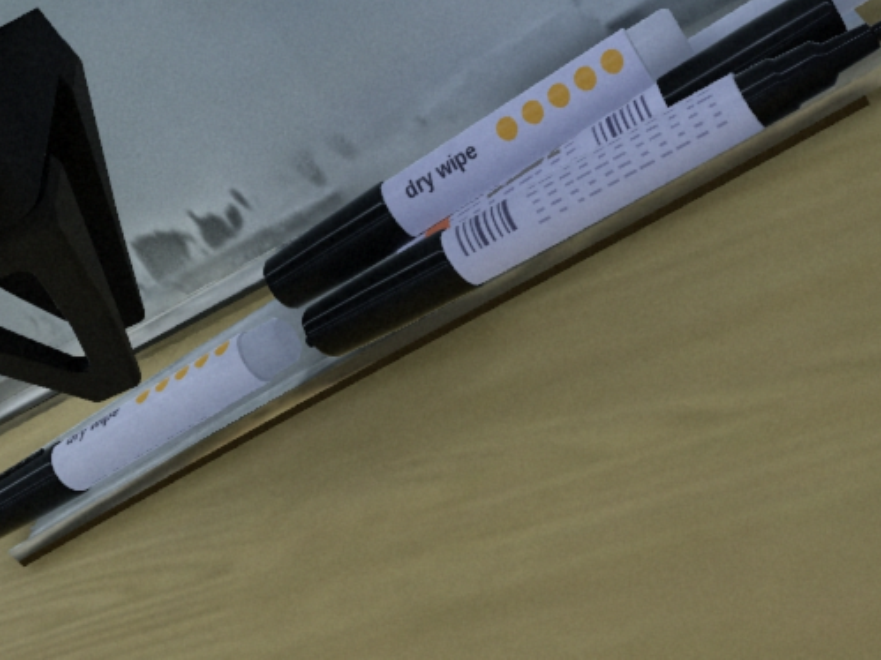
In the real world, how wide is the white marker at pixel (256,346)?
16 millimeters.
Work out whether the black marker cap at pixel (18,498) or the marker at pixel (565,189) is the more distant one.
The black marker cap.
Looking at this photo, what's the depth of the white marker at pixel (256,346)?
332 millimeters.
